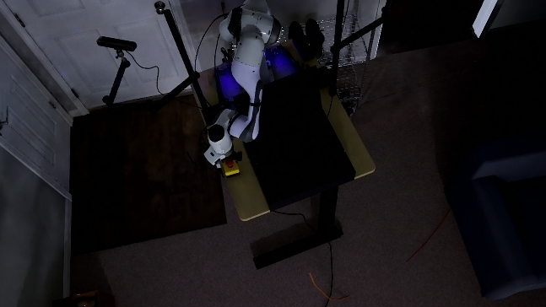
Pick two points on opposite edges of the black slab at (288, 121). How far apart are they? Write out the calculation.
True span ≈ 41.9 cm
Endpoints: (273, 81), (306, 169)
Span in pixels = √((306 − 273)² + (169 − 81)²) = 94 px
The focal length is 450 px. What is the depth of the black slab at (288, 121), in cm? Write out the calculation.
Depth = focal length × true span ÷ span in pixels = 450 × 41.9 ÷ 94 = 200.6 cm
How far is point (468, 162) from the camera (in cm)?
264.0
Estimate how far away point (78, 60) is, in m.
3.233
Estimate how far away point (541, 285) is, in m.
2.634
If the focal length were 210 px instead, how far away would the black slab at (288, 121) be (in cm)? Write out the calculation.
Depth = focal length × true span ÷ span in pixels = 210 × 41.9 ÷ 94 = 93.6 cm
